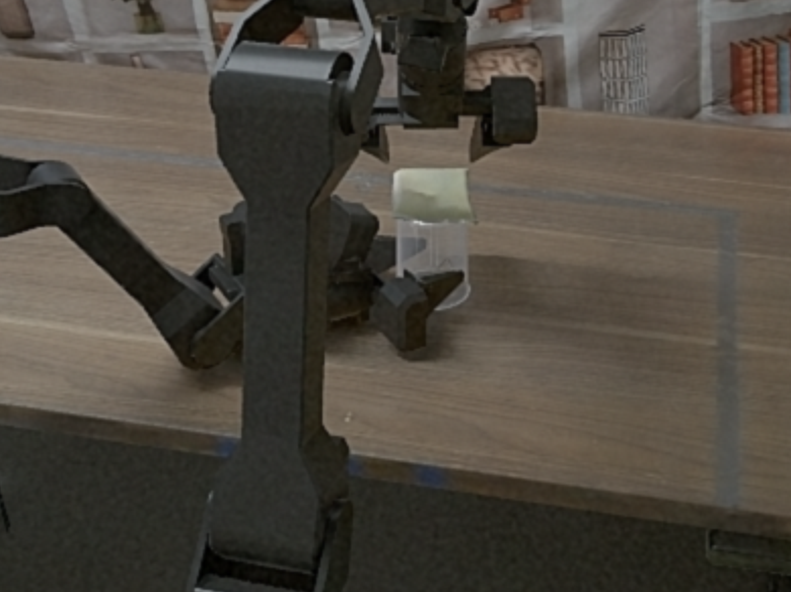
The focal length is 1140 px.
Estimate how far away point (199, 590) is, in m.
0.679
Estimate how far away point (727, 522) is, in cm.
89.2
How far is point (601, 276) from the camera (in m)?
1.181
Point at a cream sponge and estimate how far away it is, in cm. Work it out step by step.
Position in the image: (437, 191)
Opposite edges: (391, 196), (468, 196)
Size in the image = 468 - 391 = 77 px
Physical size ≈ 7.3 cm
Distance from the camera = focal length × physical size / size in the image = 1140 × 7.3 / 77 = 108.1 cm
